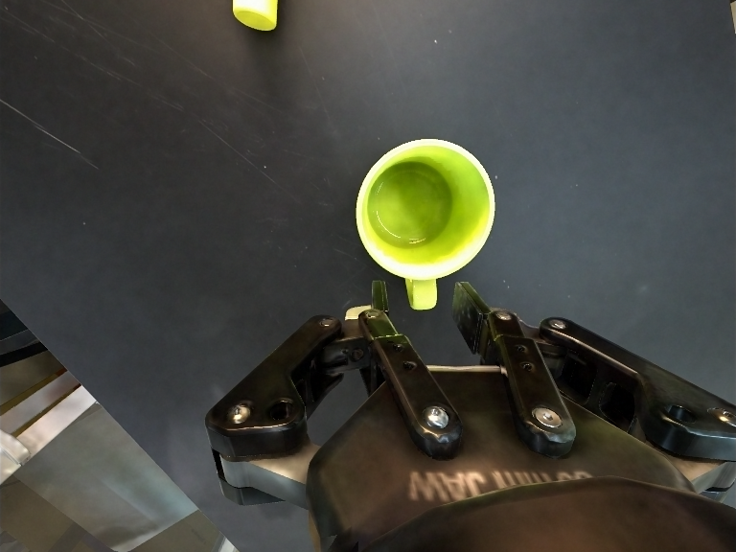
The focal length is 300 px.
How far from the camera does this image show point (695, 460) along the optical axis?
0.074 metres

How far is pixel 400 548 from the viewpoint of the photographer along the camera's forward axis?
1.46 inches

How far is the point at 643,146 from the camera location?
0.876ft

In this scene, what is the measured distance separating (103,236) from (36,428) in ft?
1.551

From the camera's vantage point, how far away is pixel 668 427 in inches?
2.92

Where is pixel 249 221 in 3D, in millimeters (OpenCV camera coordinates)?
(-111, -51, 285)

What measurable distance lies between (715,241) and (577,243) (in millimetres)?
132

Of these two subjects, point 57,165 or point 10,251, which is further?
point 10,251

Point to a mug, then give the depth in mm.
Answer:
[419, 214], 273 mm

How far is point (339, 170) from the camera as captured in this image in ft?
0.893

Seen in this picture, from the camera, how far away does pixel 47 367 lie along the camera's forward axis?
45.19 inches

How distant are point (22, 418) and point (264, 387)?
0.801m

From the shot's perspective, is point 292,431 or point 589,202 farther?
point 589,202

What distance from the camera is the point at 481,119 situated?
0.856 ft

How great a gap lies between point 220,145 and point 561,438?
30.3 cm

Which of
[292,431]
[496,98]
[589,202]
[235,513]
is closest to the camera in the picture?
[292,431]

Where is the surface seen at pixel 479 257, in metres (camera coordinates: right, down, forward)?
(0.109, -0.018, 0.295)

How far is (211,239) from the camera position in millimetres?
289
